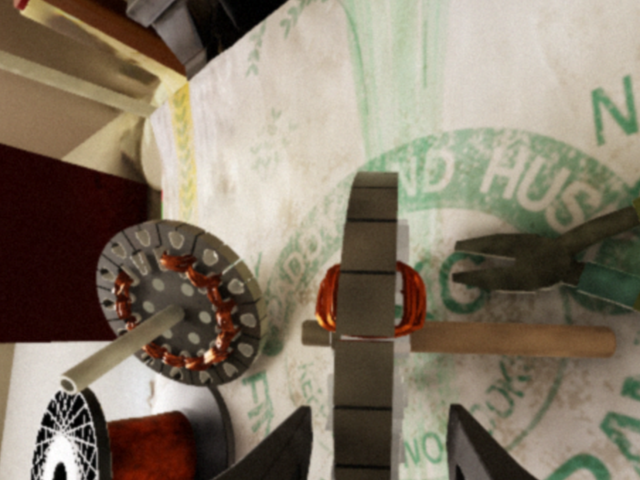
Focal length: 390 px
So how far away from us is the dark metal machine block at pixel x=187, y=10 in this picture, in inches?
The dark metal machine block at pixel x=187, y=10 has a depth from the camera of 17.2 inches.

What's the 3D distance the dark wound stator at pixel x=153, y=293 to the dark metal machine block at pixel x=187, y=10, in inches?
Measured point to point, the dark wound stator at pixel x=153, y=293 and the dark metal machine block at pixel x=187, y=10 are 11.9 inches apart.

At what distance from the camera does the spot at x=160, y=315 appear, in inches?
The camera sees the spot at x=160, y=315 at a depth of 10.6 inches.

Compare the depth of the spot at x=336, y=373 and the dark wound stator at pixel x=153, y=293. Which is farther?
For the spot at x=336, y=373 versus the dark wound stator at pixel x=153, y=293, the deeper object is the dark wound stator at pixel x=153, y=293.

